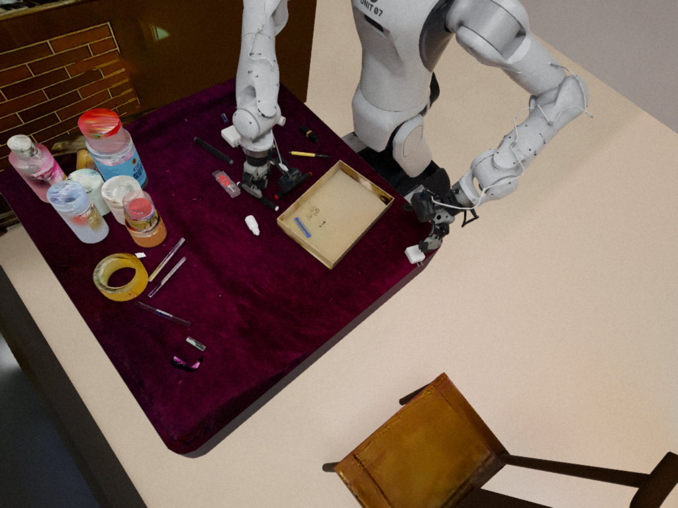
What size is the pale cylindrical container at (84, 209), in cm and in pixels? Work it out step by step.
Real size: about 17.9 cm
Opposite edges: (56, 182), (102, 239)
Apparent size = sqrt((102 - 56)^2 + (239 - 182)^2) = 73 px
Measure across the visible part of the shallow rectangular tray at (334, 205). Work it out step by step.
Real size: about 22.1 cm
Opposite edges: (309, 188), (362, 236)
Apparent size = sqrt((362 - 309)^2 + (236 - 188)^2) = 72 px
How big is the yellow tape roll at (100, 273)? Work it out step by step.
Real size: about 12.0 cm
Opposite edges: (105, 258), (137, 296)
Apparent size = sqrt((137 - 105)^2 + (296 - 258)^2) = 50 px
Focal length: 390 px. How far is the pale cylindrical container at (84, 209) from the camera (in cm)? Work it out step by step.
Distance from the camera = focal length * real size / apparent size = 390 * 17.9 / 73 = 95.6 cm
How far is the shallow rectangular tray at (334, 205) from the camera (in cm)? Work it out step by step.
Distance from the camera = focal length * real size / apparent size = 390 * 22.1 / 72 = 119.7 cm
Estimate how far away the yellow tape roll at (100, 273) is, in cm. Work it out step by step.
Distance from the camera = focal length * real size / apparent size = 390 * 12.0 / 50 = 93.6 cm
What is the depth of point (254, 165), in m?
1.03
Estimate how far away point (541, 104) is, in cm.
100.6
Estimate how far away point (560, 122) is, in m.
0.96
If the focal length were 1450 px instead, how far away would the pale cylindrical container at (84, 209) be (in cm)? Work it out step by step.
Distance from the camera = focal length * real size / apparent size = 1450 * 17.9 / 73 = 355.5 cm
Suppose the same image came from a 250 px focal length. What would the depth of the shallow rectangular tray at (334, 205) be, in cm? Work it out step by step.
Distance from the camera = focal length * real size / apparent size = 250 * 22.1 / 72 = 76.7 cm
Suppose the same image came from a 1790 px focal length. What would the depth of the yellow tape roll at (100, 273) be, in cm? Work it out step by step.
Distance from the camera = focal length * real size / apparent size = 1790 * 12.0 / 50 = 429.6 cm
